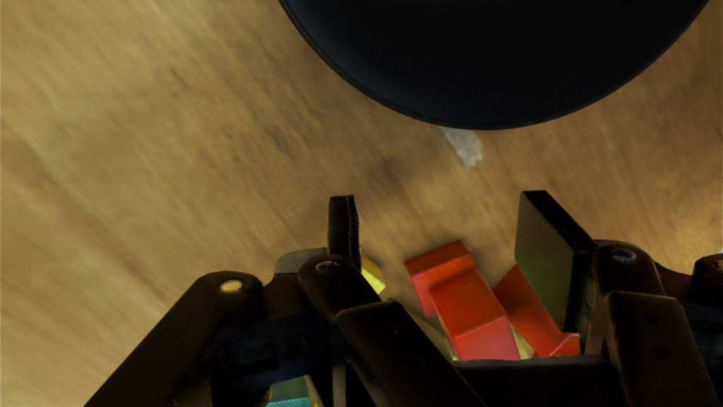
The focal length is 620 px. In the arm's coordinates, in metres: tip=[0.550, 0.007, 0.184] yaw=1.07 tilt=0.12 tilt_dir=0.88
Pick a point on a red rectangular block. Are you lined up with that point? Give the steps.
Red rectangular block: at (462, 319)
Going straight down, the gripper lands at: (359, 107)
Error right in the picture ≈ 0.039 m
Error up in the picture ≈ -0.087 m
Picture right, in the arm's axes = (cos(yaw), sin(yaw)) = (cos(1.07), sin(1.07)) = (0.480, 0.877)
Picture up, in the arm's axes = (-sin(yaw), cos(yaw)) = (-0.877, 0.480)
Move = error right * picture right + error up * picture up = 0.039 * (0.480, 0.877) + (-0.087) * (-0.877, 0.480) = (0.095, -0.008) m
New position = tip + move = (0.550, 0.007) + (0.095, -0.008) = (0.645, -0.001) m
Distance to move = sqrt(0.095^2 + (-0.008)^2) = 0.095 m
Lined up (within 0.02 m)? 0.095 >= 0.02, so no
